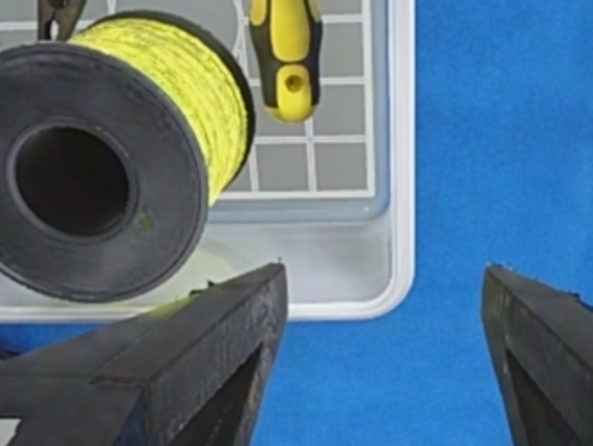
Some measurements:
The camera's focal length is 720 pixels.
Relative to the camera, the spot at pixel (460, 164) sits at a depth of 29.3 cm.
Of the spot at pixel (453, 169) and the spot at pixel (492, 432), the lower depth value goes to the spot at pixel (453, 169).
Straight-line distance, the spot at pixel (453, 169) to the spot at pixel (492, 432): 13.7 cm.
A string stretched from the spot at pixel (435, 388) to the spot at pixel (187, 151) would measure 18.7 cm.
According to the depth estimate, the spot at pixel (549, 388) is 10.7 cm from the camera.
